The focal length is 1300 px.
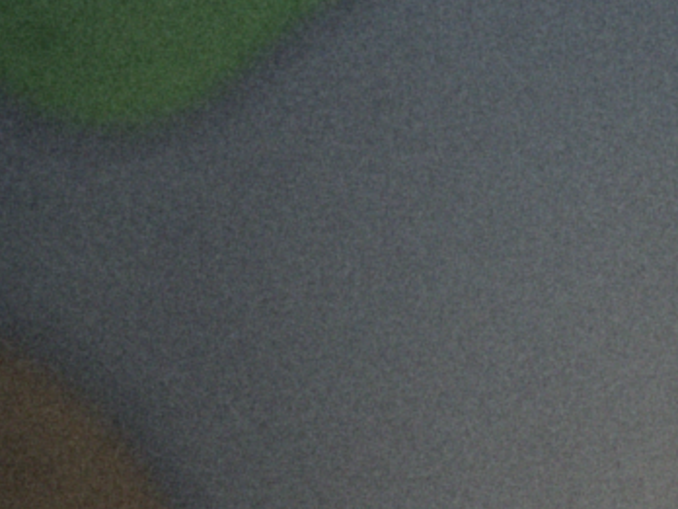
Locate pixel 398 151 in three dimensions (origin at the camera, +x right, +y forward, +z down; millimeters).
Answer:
(2, 36, -3)

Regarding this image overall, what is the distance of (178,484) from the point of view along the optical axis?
0.113 feet

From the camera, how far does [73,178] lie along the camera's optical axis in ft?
0.109

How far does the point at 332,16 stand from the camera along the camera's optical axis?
0.035 meters

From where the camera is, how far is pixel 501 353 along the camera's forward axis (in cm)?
3.8

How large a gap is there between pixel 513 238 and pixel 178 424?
11mm

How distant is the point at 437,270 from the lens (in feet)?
0.120

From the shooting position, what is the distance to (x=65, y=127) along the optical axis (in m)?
0.033

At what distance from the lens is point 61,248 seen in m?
0.033

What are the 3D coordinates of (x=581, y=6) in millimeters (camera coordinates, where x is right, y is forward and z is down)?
(7, 39, -8)

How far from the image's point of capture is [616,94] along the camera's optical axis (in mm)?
40

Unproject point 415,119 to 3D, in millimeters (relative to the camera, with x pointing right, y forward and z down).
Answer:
(2, 36, -4)

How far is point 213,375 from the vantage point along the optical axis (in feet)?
0.113

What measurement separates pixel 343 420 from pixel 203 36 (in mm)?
11
